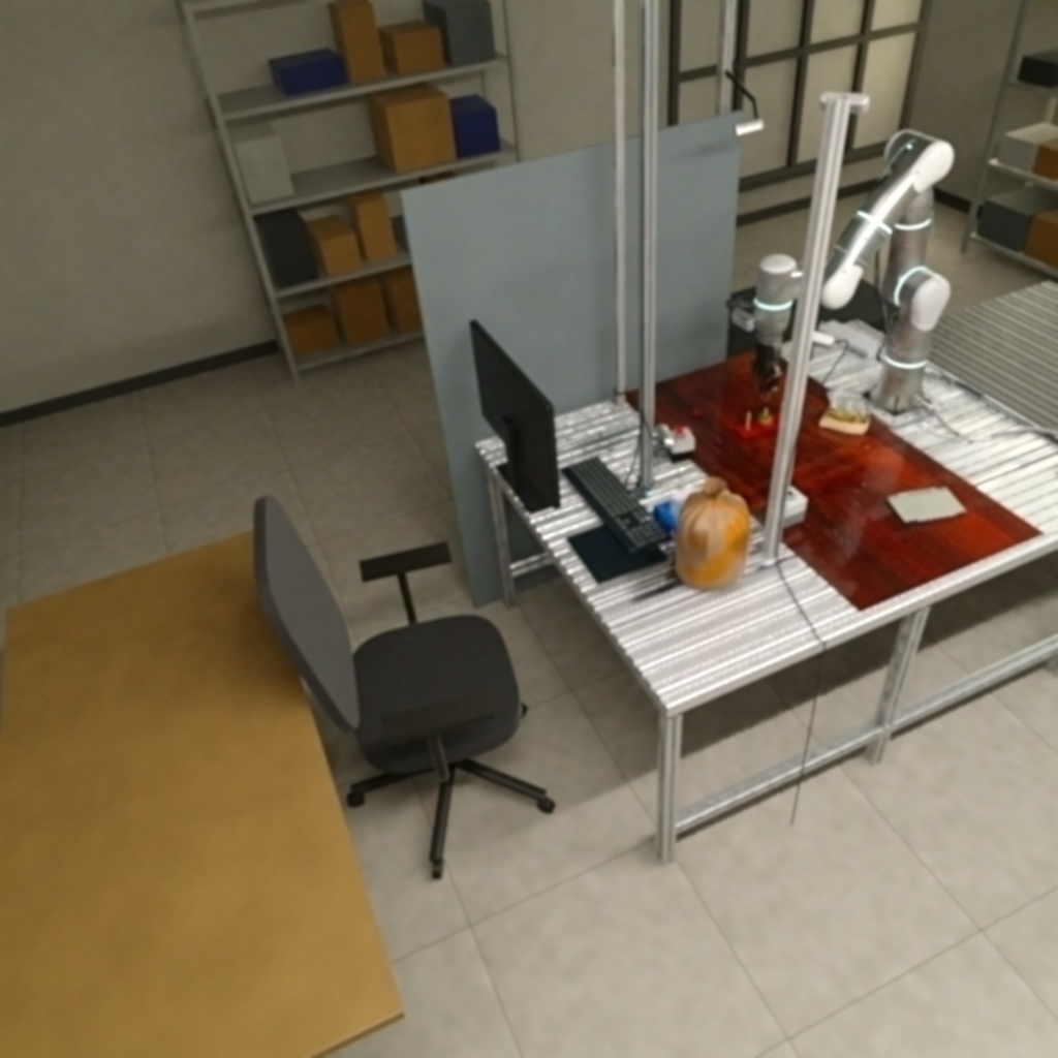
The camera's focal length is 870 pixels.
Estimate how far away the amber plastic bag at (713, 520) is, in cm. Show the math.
Real size ≈ 28.7 cm
Opposite edges: (713, 478), (713, 589)
Size in the image = 589 − 478 = 111 px
Depth = focal length × real size / size in the image = 870 × 28.7 / 111 = 224.9 cm
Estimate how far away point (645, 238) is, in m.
2.05
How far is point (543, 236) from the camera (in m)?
2.52
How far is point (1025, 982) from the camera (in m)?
2.16
